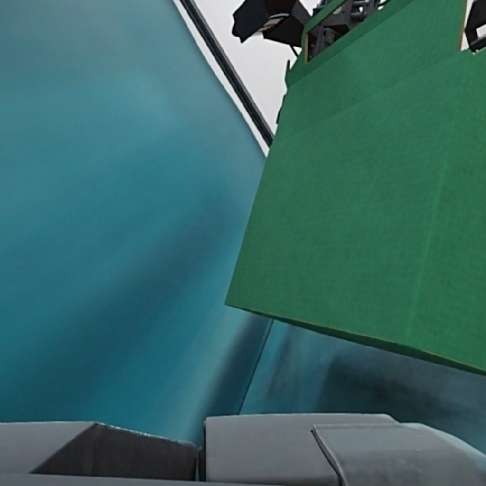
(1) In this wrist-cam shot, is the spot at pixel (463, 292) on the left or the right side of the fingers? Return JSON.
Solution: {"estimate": "right"}
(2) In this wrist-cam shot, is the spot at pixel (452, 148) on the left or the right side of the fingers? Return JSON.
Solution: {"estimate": "right"}
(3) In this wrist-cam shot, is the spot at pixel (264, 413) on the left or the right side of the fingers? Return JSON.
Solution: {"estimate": "right"}
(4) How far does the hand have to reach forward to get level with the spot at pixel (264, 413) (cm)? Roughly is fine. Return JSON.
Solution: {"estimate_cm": 32}
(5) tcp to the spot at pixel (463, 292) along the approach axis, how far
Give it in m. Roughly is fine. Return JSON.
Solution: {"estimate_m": 0.10}
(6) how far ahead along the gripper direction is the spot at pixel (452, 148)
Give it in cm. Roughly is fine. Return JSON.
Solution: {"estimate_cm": 10}
